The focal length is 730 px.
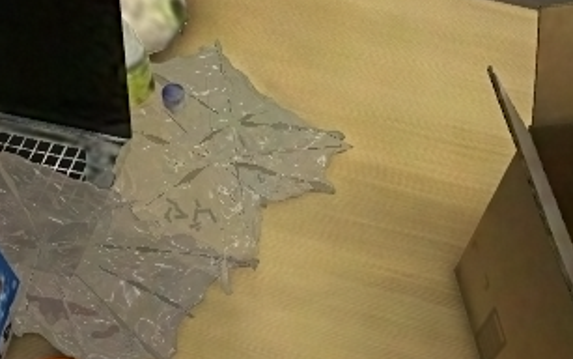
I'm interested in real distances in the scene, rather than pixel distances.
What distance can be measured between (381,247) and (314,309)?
0.113 m

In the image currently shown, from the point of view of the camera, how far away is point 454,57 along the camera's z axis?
3.350 feet

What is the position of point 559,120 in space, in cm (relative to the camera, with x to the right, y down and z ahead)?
(23.4, -5.0, 61.8)

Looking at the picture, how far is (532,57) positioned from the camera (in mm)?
1027

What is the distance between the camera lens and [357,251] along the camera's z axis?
2.765 feet

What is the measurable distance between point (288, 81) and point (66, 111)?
28.9 cm

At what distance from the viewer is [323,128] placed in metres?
0.942

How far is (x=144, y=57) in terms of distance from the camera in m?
0.887

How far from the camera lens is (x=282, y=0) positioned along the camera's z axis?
1069 millimetres

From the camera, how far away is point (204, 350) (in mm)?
769

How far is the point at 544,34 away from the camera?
0.589 meters

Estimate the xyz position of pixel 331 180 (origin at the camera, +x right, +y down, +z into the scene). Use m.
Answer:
(0.056, 0.002, 0.897)
